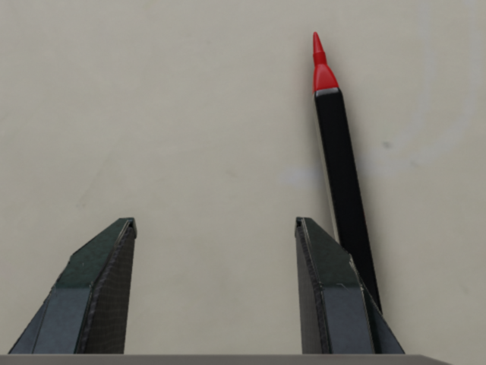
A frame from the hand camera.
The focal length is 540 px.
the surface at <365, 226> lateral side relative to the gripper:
right
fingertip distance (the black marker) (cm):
6.7
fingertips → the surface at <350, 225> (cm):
6.4
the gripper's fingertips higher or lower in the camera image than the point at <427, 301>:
higher
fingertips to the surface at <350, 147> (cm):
7.0
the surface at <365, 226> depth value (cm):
17.5
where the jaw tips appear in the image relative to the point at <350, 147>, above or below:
below
